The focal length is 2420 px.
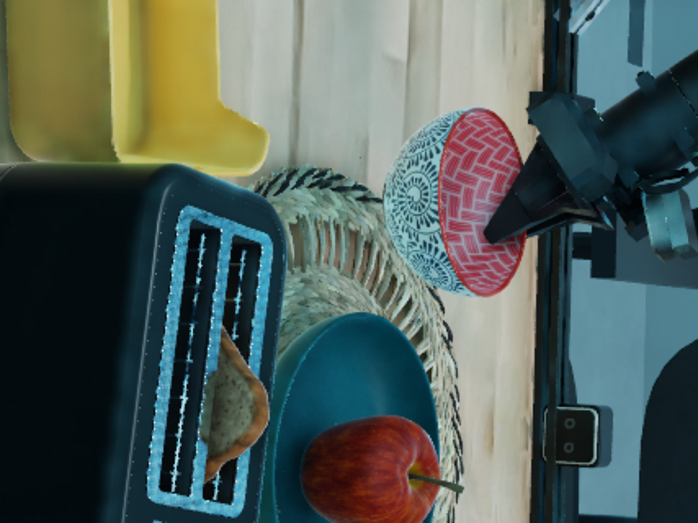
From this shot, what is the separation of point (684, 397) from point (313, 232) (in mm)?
1023

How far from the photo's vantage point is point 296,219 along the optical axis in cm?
153.8

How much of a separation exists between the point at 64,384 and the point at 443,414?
1.862ft

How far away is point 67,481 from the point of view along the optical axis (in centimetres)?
115.2

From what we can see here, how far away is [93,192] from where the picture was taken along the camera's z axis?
3.878 feet

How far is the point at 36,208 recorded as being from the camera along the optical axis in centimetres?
119.6

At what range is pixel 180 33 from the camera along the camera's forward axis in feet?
4.590

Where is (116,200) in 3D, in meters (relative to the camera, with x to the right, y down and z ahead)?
(-0.113, -0.030, 1.172)

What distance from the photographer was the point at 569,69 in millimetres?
1827

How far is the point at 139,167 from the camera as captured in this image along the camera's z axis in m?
1.185

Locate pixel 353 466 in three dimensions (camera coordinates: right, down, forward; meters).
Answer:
(0.003, 0.126, 1.486)

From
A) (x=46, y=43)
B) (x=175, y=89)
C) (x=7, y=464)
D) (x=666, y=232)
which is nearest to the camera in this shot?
(x=7, y=464)

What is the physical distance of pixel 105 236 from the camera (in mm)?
1170

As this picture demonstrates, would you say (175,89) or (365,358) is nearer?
(175,89)

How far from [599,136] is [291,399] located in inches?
10.02

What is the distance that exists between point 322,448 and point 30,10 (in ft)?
1.196

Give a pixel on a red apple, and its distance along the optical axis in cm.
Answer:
[347, 484], 148.8 cm
